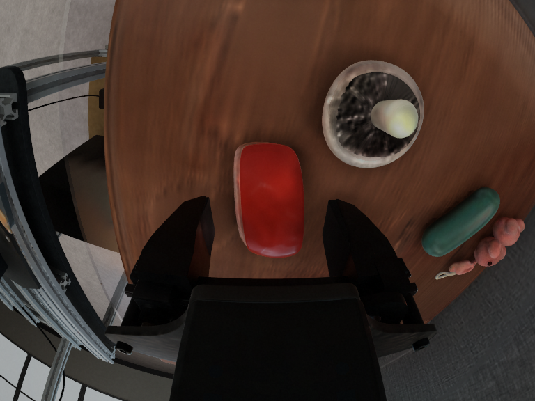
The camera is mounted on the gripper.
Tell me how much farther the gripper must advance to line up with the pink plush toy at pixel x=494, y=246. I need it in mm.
6
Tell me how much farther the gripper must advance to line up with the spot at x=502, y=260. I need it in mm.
23
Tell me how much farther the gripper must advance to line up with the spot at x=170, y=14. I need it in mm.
25
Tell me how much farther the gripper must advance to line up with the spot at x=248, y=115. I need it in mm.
26
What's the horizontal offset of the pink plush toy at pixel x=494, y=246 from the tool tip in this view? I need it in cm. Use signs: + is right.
+19.8
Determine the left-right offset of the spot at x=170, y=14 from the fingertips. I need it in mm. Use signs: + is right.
-43
